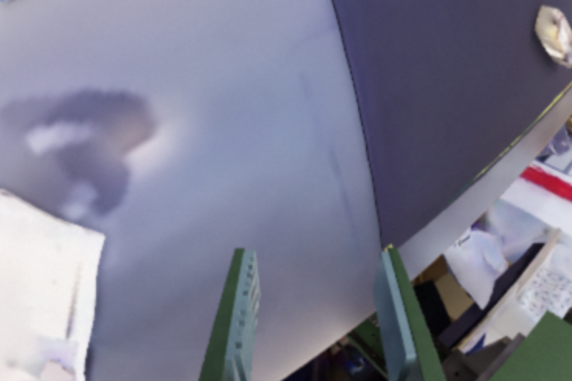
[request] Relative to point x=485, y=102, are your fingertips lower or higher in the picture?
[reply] lower
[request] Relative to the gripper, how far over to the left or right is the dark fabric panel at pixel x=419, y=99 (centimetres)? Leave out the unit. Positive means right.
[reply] 11.3
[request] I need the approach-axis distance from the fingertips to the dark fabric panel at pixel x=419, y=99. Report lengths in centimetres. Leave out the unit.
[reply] 23.8
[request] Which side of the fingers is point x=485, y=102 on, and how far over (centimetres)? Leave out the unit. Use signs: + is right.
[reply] 23.1
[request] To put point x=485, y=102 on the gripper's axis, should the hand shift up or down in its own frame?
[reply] down
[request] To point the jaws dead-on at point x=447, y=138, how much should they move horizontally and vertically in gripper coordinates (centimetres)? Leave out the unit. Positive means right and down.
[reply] 16.4, 5.9
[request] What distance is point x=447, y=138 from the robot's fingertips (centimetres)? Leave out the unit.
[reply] 31.9
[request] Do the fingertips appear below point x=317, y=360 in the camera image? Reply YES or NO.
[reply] NO
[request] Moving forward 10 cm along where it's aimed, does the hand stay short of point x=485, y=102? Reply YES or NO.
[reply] YES
